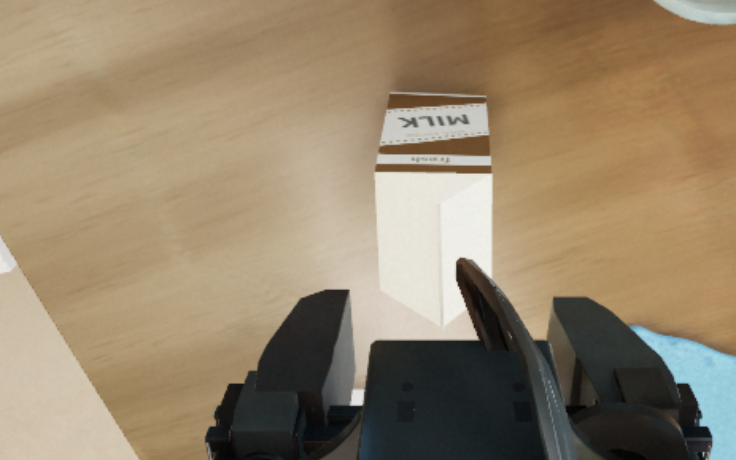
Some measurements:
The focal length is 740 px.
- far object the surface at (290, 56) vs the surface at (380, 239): The surface at (290, 56)
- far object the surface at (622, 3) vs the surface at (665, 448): The surface at (622, 3)
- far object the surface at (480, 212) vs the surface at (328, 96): The surface at (328, 96)
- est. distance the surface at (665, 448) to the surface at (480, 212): 10.1 cm
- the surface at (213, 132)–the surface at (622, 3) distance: 16.4 cm
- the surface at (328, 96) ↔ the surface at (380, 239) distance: 8.6 cm
